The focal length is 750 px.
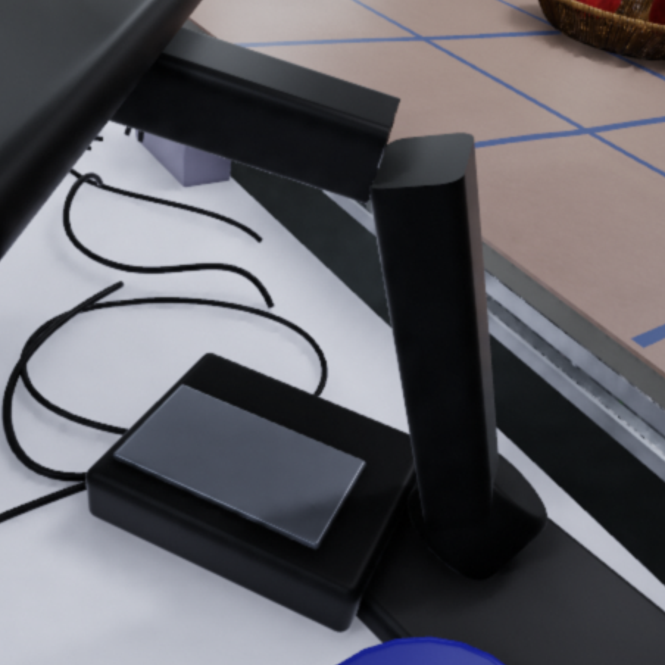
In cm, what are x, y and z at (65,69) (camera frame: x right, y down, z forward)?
(-6.8, -6.6, 19.8)

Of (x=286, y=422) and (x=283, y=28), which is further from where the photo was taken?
(x=283, y=28)

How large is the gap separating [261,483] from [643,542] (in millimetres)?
1126

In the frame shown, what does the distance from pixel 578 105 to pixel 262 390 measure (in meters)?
0.49

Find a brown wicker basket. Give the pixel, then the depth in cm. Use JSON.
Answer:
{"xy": [615, 27], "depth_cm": 87.5}

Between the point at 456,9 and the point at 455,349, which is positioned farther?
the point at 456,9

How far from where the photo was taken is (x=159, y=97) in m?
0.27

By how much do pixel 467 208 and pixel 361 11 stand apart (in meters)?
0.70

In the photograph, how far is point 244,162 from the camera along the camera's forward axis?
27.8 centimetres

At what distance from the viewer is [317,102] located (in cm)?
26.6

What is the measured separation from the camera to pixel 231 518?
0.36 metres

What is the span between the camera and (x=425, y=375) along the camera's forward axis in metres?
0.31

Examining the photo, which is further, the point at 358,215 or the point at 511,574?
the point at 358,215

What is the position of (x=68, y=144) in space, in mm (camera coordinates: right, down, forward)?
(-61, -43, 180)

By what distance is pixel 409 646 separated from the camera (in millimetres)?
304

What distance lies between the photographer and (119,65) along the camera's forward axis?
0.708ft

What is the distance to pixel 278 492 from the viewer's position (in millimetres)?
373

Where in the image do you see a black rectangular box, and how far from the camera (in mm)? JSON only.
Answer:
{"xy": [191, 424], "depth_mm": 402}

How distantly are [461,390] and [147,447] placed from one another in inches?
6.65
